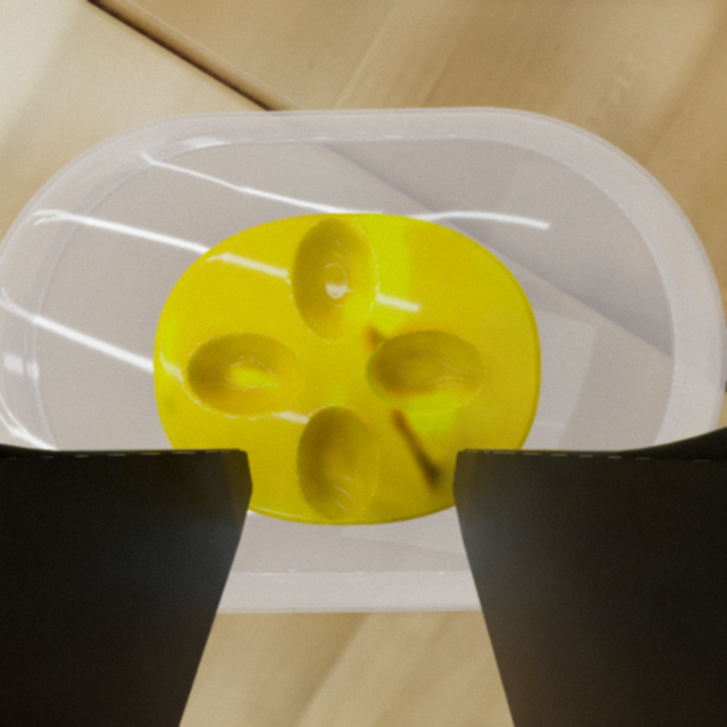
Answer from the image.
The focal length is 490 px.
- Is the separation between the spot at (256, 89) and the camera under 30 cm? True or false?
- True.
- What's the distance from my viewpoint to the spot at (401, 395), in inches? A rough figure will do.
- Close to 5 in.
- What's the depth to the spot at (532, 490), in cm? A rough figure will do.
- Depth: 6 cm.
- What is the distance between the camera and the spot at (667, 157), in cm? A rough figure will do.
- Roughly 18 cm from the viewpoint.
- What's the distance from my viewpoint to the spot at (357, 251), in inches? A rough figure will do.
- Maybe 5 in.
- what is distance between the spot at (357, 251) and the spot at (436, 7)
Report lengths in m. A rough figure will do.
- It comes to 0.11 m.
